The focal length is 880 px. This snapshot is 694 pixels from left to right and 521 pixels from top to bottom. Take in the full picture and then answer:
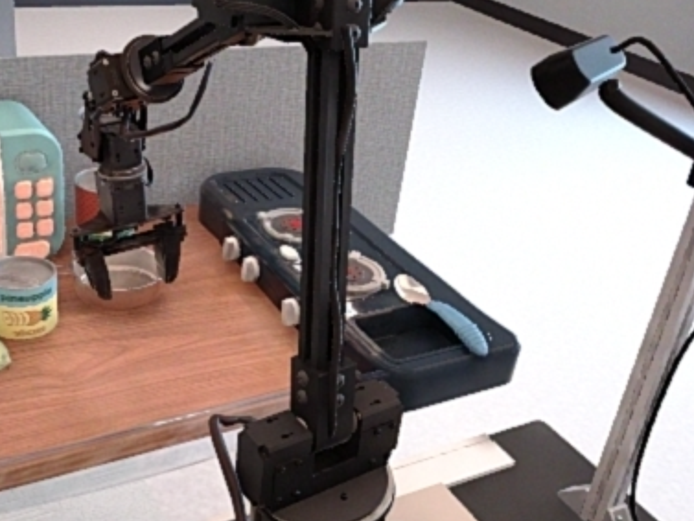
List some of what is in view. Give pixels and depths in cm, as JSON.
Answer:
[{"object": "blue-handled spoon", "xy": [404, 289], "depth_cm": 89.3}]

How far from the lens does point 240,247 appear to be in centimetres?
97.0

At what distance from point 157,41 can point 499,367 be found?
44.3 centimetres

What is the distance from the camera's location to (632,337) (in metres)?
2.328

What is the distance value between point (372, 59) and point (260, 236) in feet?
1.105

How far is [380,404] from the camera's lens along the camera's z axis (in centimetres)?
54.6

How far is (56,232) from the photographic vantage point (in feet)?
3.042

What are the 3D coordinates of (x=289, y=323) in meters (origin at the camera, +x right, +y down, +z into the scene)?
(-0.057, 0.062, 0.875)

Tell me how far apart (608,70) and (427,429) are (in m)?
1.433

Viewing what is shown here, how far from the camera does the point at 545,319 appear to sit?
2.352 metres

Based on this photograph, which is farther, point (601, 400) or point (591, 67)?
point (601, 400)

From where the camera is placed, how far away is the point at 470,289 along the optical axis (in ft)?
7.998

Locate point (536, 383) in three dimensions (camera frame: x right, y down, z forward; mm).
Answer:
(440, 287, 2081)

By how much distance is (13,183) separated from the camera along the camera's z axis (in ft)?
2.870

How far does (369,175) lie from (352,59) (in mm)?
820

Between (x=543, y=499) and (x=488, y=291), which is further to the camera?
(x=488, y=291)

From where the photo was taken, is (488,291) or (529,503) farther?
(488,291)

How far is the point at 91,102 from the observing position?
0.668 m
